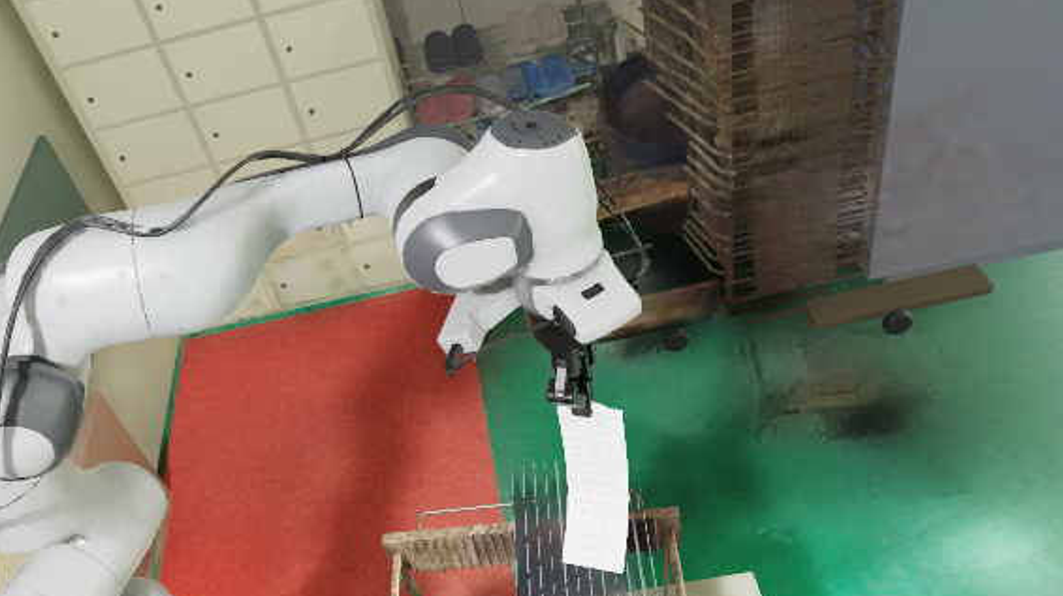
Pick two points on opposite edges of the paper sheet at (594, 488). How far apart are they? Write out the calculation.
Real span ≈ 6.9 cm
Edge pixels: (568, 489), (628, 487)
Span in pixels = √((628 − 568)² + (489 − 487)²) = 60 px
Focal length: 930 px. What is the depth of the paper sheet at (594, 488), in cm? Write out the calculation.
Distance = focal length × real span ÷ span in pixels = 930 × 6.9 ÷ 60 = 107.0 cm
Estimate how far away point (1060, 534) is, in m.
2.138
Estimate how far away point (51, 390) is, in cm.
74.0
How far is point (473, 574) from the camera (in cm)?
240.6
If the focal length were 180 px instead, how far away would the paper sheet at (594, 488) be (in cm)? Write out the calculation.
Distance = focal length × real span ÷ span in pixels = 180 × 6.9 ÷ 60 = 20.7 cm
